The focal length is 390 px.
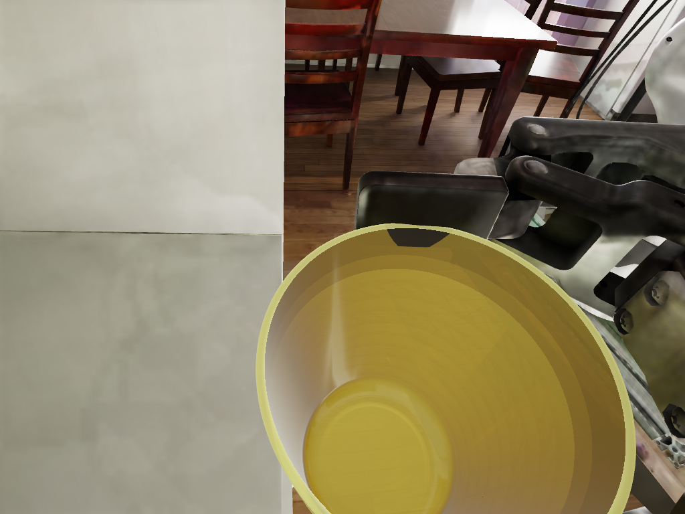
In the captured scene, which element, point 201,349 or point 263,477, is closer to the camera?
point 263,477

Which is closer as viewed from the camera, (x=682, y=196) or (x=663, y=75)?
(x=682, y=196)

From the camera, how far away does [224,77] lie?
7.92 inches

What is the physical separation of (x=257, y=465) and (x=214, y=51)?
0.200m

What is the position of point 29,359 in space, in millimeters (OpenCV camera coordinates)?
(-164, 54, 206)

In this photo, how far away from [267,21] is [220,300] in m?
0.156

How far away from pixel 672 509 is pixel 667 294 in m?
0.042

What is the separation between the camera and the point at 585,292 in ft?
0.352

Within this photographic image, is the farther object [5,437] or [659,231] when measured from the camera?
[5,437]

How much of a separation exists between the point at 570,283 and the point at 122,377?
211 mm

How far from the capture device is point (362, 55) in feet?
5.118

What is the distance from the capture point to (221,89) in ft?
0.674

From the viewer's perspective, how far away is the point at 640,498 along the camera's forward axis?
0.575 metres

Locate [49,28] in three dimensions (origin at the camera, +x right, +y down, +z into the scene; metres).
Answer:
(-0.133, -0.104, 0.178)

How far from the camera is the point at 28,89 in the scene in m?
0.197

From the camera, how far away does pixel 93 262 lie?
0.253 metres

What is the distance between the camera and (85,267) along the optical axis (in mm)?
249

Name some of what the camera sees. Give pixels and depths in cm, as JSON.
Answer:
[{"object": "chair", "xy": [325, 102], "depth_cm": 179.3}]
